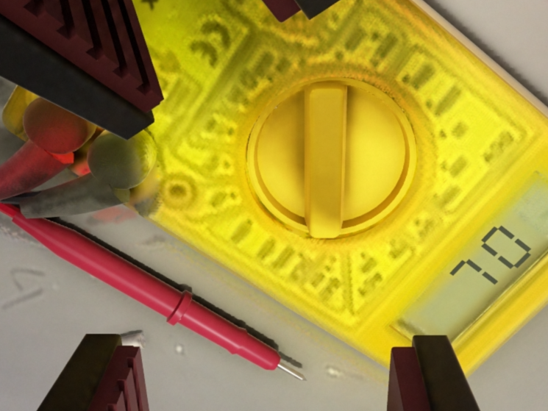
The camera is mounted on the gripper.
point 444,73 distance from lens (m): 0.118
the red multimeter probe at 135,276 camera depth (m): 0.162
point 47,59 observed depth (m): 0.063
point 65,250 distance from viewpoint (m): 0.158
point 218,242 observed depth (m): 0.137
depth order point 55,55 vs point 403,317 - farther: point 403,317
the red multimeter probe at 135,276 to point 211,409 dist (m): 0.055
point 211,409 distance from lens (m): 0.189
